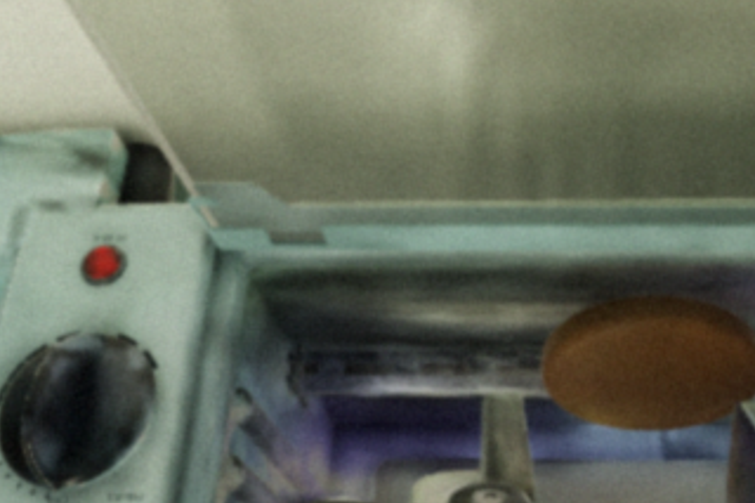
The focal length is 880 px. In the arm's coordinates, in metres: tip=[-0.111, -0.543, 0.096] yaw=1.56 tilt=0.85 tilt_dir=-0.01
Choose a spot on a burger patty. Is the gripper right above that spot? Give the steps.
Burger patty: pixel (588, 364)
Spot straight below the gripper: (603, 161)
Gap right in the image: about 0.008 m
Gap up in the image: about -0.087 m
Image right, in the arm's axes = (cos(yaw), sin(yaw)) = (cos(1.56), sin(1.56)) = (0.011, 1.000)
Image up, in the arm's axes = (-sin(yaw), cos(yaw)) = (-1.000, 0.011)
Move = gap right * image right + gap up * image up = 0.008 * (0.011, 1.000) + (-0.087) * (-1.000, 0.011) = (0.087, 0.007) m
Goal = tip + move = (-0.111, -0.543) + (0.087, 0.007) = (-0.024, -0.536) m
Distance to move = sqrt(0.087^2 + 0.007^2) = 0.087 m
Lined up (within 0.02 m)? 0.087 >= 0.02, so no
